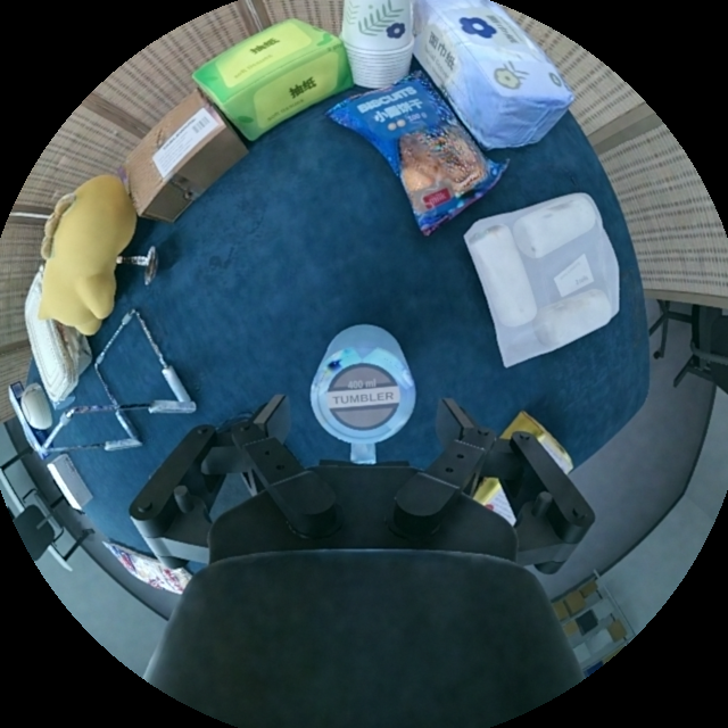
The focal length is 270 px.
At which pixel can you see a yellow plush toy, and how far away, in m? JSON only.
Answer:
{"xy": [87, 298], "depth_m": 0.168}

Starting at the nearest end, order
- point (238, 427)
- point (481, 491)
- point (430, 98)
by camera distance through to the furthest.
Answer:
1. point (238, 427)
2. point (430, 98)
3. point (481, 491)

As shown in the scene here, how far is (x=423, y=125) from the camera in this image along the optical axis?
0.16 metres

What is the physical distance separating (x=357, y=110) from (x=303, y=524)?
0.30 meters

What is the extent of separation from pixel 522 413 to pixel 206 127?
45.0 cm

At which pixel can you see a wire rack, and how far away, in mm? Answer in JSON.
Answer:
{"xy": [172, 380], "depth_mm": 253}

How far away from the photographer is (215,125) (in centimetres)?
14.2

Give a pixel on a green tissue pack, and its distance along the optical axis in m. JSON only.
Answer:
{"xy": [299, 69], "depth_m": 0.130}

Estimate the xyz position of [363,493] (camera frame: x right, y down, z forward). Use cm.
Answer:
(0.0, 3.7, 7.0)

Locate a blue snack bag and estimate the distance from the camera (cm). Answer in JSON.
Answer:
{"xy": [423, 154], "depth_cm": 16.7}

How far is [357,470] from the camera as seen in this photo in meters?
0.08

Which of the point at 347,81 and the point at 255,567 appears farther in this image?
the point at 347,81

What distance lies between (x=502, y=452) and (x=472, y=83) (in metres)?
0.29

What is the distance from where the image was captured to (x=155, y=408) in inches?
8.16

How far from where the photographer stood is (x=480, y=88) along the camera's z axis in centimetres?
12.3

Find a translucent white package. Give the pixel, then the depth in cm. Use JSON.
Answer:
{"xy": [520, 272], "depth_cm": 19.4}

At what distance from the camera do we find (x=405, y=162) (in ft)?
0.60

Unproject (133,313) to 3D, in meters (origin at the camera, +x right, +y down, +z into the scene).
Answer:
(-0.289, -0.063, 0.240)

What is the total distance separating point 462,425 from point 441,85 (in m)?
0.34

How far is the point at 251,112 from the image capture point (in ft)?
0.50

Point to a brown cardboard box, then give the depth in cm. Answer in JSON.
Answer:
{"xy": [200, 154], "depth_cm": 15.5}

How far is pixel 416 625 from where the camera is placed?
16 millimetres

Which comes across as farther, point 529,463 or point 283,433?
point 283,433
